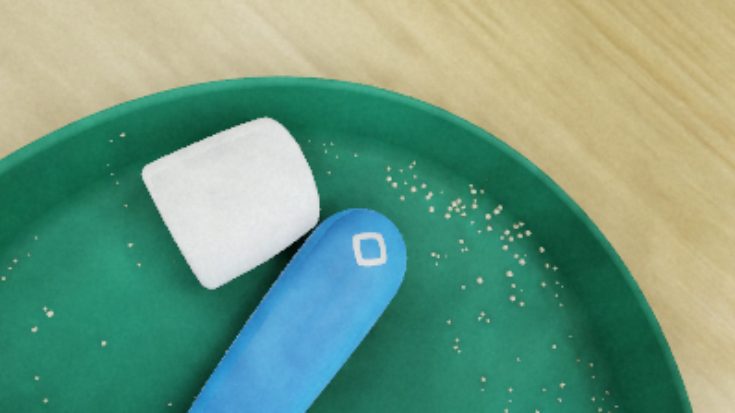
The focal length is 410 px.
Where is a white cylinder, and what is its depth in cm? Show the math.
Location: (211, 207)
Edge pixels: (170, 232), (308, 163)
Size in pixels = sqrt((308 - 170)**2 + (232 - 163)**2) = 154 px
True size ~ 2.9 cm
Depth = focal length * true size / size in pixels = 410 * 2.9 / 154 = 7.7 cm
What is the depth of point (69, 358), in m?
0.085
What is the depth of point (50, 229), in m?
0.089
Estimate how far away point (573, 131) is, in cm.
14.6
